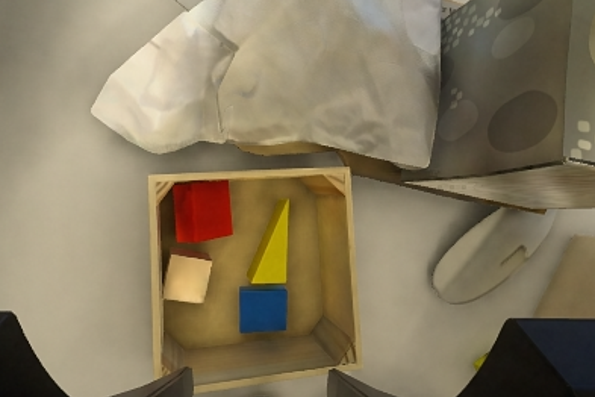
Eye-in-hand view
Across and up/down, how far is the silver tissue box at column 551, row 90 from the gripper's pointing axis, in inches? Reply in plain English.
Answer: The in-plane displacement from the gripper axis to the silver tissue box at column 551, row 90 amounts to 5.0 in to the right and 3.4 in up.
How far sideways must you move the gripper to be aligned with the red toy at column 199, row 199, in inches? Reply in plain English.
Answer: I need to move sideways to line up with the red toy at column 199, row 199, and the move is 1.7 in to the left.
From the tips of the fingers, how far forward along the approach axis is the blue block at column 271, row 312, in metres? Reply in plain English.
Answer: In the gripper's forward direction, the gap from the tips to the blue block at column 271, row 312 measures 0.126 m.
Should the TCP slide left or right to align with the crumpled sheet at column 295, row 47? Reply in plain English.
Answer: Relative to my fingers, the crumpled sheet at column 295, row 47 is on my right.
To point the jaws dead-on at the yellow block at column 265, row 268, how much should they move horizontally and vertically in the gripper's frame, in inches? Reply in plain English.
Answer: To line the gripper up with the yellow block at column 265, row 268 in its own frame, it should move 0.1 in to the right and 2.1 in down.
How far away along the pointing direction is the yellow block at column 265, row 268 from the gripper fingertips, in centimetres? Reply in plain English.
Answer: The remaining forward travel before the fingers are even with the yellow block at column 265, row 268 is 13.1 cm.
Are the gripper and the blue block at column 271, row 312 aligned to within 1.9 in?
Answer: No.
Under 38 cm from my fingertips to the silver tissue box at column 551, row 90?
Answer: Yes.
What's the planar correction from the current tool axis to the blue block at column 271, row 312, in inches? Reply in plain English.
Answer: To line the gripper up with the blue block at column 271, row 312 in its own frame, it should move 0.3 in to the right and 3.5 in down.
